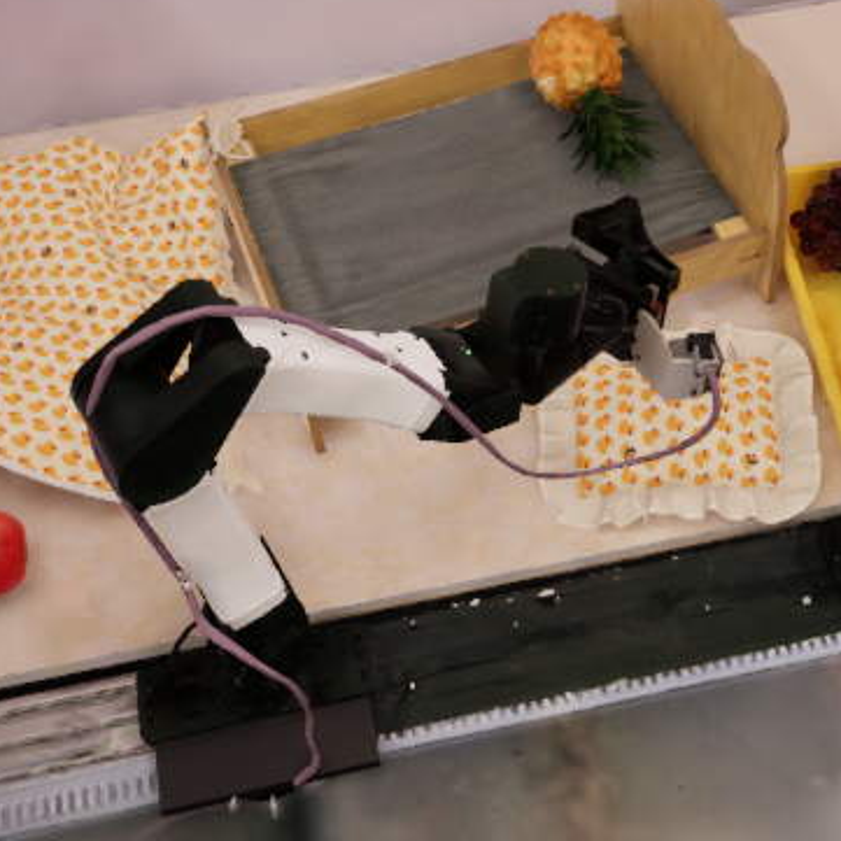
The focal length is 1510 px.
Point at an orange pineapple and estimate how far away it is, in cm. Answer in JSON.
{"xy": [571, 71], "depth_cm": 156.1}
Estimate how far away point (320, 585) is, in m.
1.361
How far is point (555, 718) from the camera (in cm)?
127.3
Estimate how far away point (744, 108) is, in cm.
144.4
